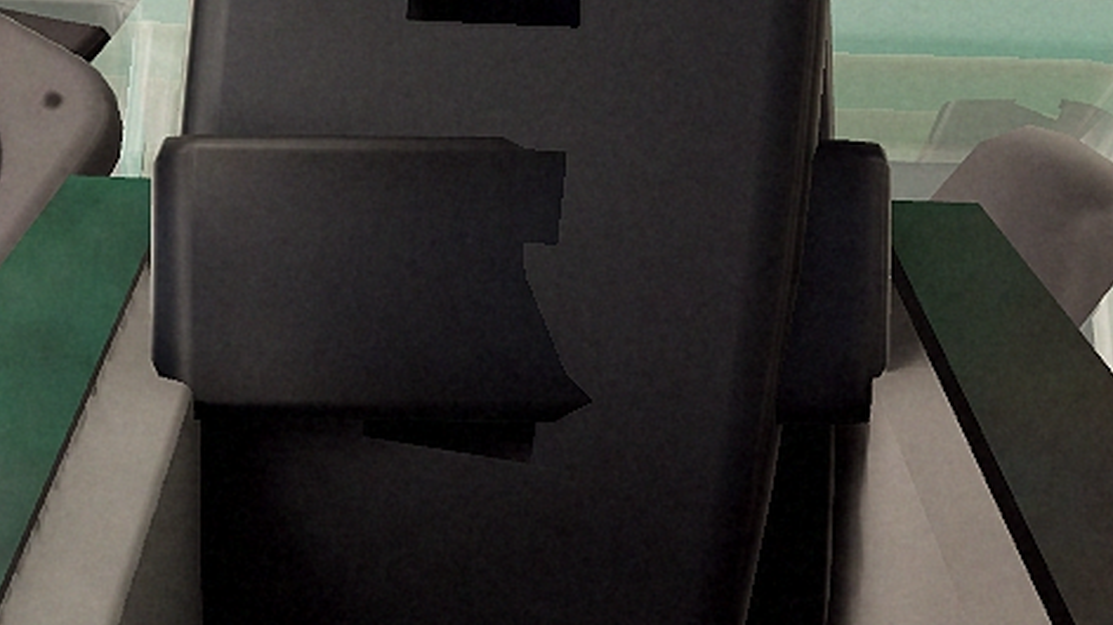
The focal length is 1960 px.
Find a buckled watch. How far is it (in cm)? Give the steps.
Location: (501, 413)
Edges: (150, 320), (888, 320)
Apparent size = 888 - 150 = 738 px
Real size ~ 2.2 cm
Depth = focal length * real size / apparent size = 1960 * 2.2 / 738 = 5.8 cm
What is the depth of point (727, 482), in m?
0.058
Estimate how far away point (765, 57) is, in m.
0.058
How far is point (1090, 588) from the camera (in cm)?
4.9
